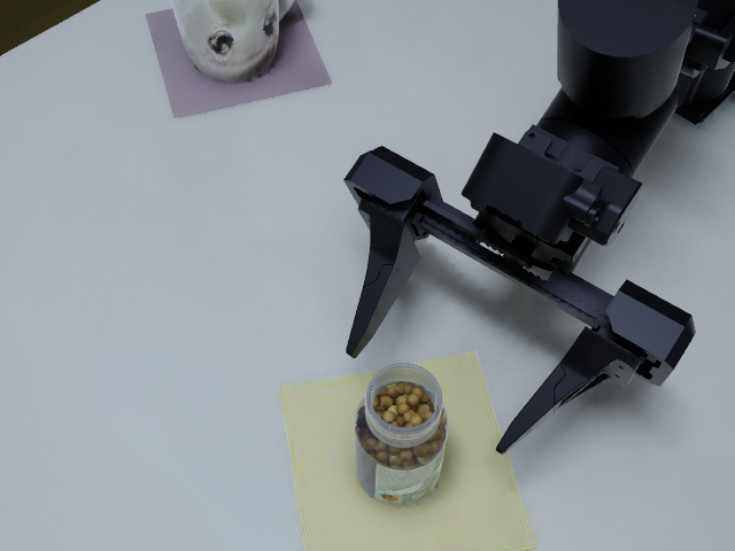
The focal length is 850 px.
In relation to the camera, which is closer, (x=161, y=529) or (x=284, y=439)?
(x=161, y=529)

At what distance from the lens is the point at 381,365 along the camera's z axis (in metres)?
0.51

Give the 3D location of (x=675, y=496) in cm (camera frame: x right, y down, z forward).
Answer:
(16.7, 12.0, 46.3)

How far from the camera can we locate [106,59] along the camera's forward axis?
0.65 metres

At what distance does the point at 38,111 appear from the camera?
24.34 inches

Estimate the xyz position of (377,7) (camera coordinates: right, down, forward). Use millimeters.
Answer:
(8, -216, 687)

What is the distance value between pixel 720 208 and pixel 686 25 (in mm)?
256

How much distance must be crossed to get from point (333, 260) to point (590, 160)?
0.19 m

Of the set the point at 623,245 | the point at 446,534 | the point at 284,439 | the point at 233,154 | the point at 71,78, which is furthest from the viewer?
the point at 71,78

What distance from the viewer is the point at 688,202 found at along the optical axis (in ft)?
1.89

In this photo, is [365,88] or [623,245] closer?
[623,245]

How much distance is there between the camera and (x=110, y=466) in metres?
0.47

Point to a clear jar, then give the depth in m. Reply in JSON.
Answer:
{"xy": [403, 449], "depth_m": 0.404}

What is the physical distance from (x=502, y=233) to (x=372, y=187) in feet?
0.25

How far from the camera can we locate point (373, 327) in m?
0.45

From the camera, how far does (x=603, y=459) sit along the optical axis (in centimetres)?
47.4

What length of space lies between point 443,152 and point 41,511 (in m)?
0.34

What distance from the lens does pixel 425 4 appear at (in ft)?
2.26
